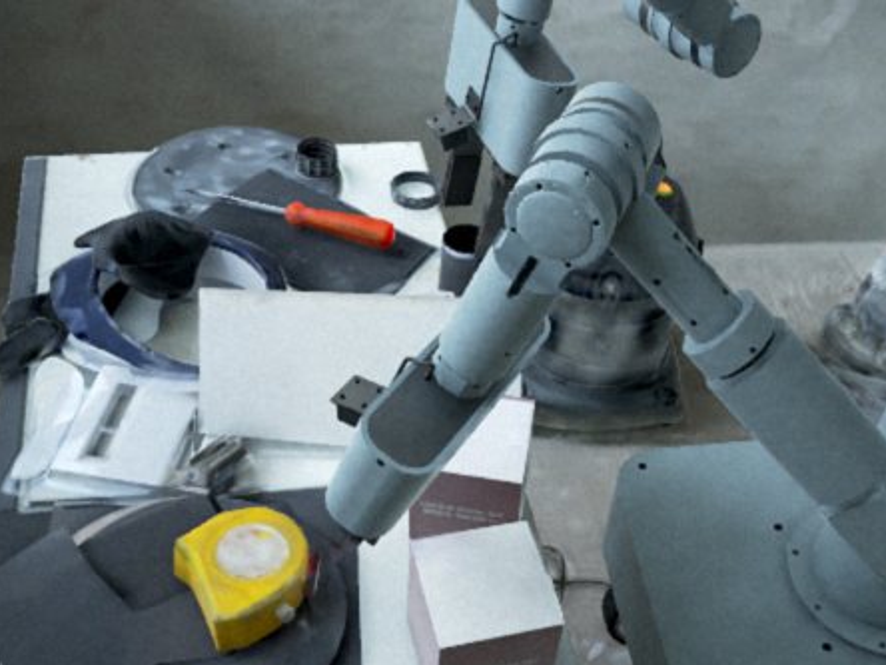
Is the yellow tape measure near (248, 600) more than 15 centimetres in width? Reply YES or NO. NO
Where along the depth axis is the blue headgear near (86, 286), counting from the camera (centimetres)? Roughly is fine. 99 centimetres
How much distance separates the camera from the white cover plates near (128, 456) (centimetres)? Roughly is fine. 88 centimetres
Tell me the distance from the viewpoint to the dark grey sheet near (148, 546). In centimetres, please. Roughly is fine. 82 centimetres
